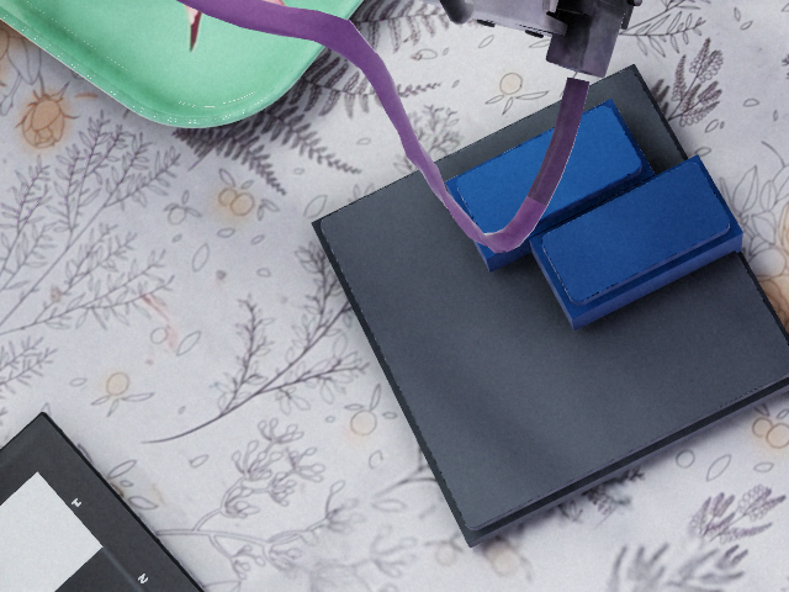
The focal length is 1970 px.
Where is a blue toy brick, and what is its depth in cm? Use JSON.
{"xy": [698, 227], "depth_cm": 65.3}
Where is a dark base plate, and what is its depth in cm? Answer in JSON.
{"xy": [471, 353], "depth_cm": 67.0}
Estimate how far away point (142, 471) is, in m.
0.689
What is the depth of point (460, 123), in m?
0.711
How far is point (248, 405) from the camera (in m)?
0.691
